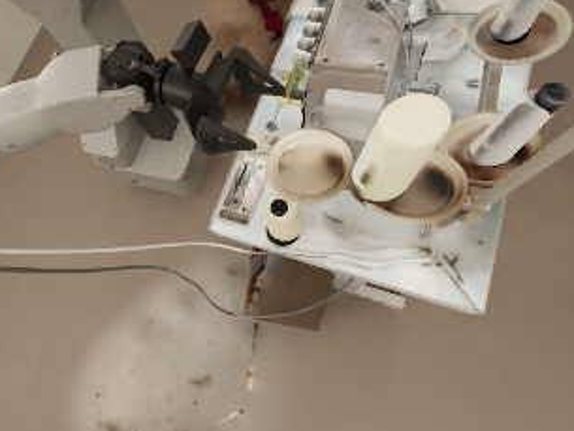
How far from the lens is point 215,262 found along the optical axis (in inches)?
55.86

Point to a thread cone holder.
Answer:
(463, 194)

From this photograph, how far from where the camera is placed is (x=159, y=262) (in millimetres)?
1428

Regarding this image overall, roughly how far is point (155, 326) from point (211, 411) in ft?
1.452

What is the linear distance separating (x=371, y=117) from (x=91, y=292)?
4.950 feet

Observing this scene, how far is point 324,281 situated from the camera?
1052 millimetres

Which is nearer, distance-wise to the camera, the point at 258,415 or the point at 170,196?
the point at 258,415

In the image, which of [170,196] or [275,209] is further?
[170,196]

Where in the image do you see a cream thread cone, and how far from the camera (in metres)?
(413,134), 0.325 metres

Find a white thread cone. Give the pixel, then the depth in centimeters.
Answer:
(524, 4), 52.8 centimeters

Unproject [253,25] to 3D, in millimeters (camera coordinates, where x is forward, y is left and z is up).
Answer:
(1913, 232, 1133)

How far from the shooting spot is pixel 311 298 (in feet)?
3.389

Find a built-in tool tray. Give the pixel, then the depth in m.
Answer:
(253, 179), 0.725 m

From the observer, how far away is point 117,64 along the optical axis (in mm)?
403

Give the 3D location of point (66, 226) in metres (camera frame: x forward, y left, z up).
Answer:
(1.518, 1.254, -0.064)

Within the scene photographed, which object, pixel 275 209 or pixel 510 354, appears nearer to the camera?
pixel 275 209

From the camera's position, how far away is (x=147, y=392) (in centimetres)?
122.4

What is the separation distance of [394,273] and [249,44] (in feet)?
5.649

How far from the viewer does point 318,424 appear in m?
1.187

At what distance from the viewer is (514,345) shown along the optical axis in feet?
4.199

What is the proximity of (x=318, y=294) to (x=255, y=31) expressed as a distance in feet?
5.356
